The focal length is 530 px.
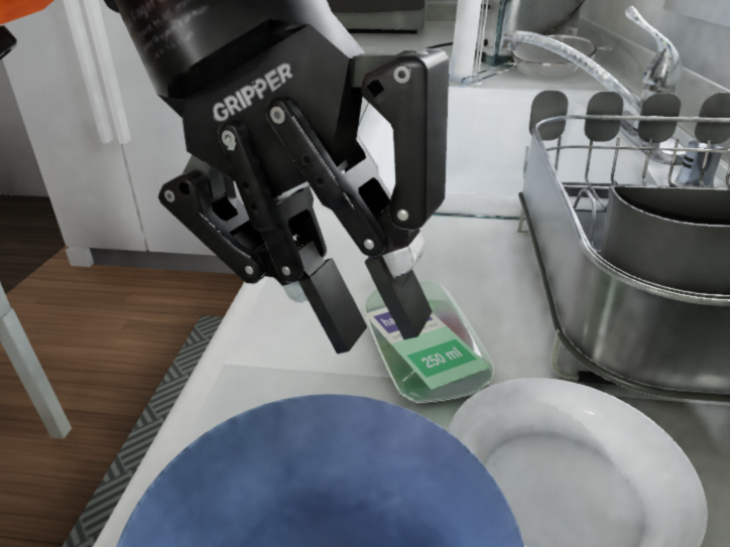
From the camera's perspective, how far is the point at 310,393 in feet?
1.273

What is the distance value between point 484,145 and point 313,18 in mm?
1040

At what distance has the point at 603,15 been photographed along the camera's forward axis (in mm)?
1551

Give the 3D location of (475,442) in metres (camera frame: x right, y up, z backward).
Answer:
(0.068, -0.104, -0.328)

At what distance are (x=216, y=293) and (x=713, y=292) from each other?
1.995m

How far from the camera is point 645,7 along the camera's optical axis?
124.6 centimetres

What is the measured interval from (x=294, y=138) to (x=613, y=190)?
21.5 centimetres

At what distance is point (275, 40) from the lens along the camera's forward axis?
0.185 m

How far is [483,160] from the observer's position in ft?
3.868

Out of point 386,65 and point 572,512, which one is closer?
point 386,65

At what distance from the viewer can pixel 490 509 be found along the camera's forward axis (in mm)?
249

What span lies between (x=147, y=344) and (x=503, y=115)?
4.620 feet

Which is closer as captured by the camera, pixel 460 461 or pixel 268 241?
pixel 268 241

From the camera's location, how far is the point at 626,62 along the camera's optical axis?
1.306 meters

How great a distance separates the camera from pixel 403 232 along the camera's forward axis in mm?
202

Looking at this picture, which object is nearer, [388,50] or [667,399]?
[667,399]

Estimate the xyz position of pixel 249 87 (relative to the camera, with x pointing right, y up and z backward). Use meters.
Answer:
(-0.043, 0.069, -0.198)
